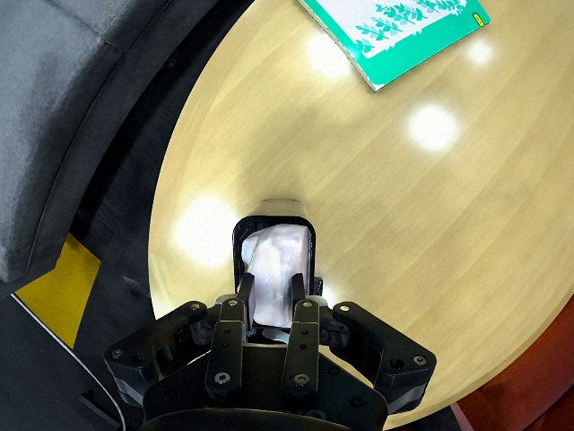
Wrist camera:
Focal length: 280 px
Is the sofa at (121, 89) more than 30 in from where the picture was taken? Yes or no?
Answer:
No
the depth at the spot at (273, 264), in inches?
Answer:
Approximately 6.8 in
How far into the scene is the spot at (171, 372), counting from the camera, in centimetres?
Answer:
Approximately 11.1 cm
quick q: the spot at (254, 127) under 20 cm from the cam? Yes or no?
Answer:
No
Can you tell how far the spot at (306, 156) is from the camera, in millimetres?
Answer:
Approximately 305 mm
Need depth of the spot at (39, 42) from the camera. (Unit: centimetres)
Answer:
Approximately 35.5 cm
